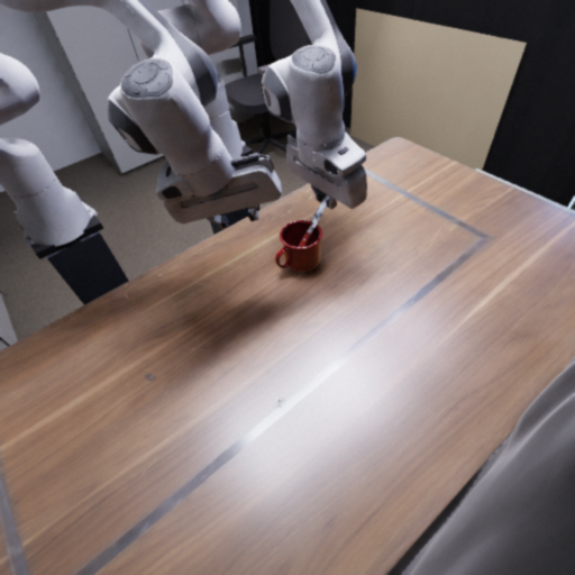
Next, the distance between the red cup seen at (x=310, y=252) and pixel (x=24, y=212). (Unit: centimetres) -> 69.3
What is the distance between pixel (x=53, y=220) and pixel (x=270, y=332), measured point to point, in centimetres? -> 62.1
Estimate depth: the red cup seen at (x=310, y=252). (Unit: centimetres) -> 80.0
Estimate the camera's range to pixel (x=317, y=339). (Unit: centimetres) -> 72.5
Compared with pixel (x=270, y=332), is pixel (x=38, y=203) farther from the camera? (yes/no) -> Yes.
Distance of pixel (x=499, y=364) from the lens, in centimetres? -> 66.1
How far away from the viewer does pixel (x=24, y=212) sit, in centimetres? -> 89.7
